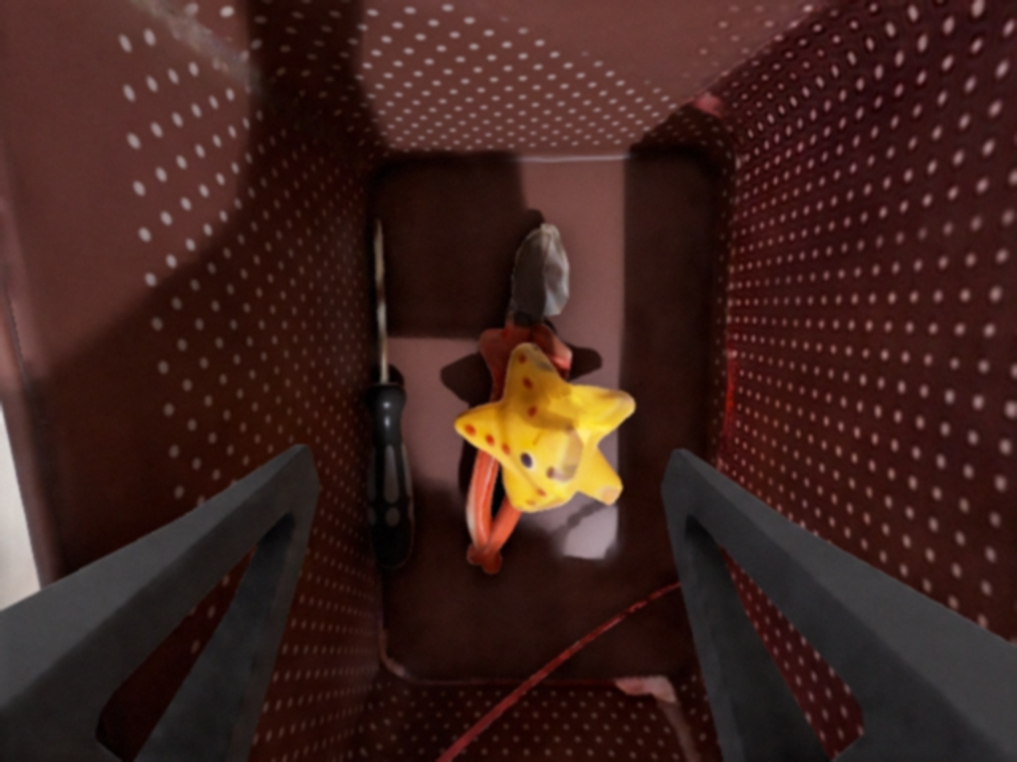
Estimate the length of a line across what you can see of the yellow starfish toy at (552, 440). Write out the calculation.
Actual size ≈ 6.4 cm
Edges: (483, 404), (619, 476)
Size in pixels = √((619 - 483)² + (476 - 404)²) = 154 px
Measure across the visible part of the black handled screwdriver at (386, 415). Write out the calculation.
Actual size ≈ 14.6 cm
Edges: (382, 241), (391, 568)
Size in pixels = √((391 - 382)² + (568 - 241)²) = 327 px
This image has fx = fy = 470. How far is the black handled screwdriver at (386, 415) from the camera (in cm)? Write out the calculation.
Depth = focal length × actual size / size in pixels = 470 × 14.6 / 327 = 21.0 cm
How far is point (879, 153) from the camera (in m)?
0.120
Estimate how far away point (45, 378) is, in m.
0.074
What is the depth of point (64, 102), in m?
0.079
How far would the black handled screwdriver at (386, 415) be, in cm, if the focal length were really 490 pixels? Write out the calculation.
Depth = focal length × actual size / size in pixels = 490 × 14.6 / 327 = 21.9 cm
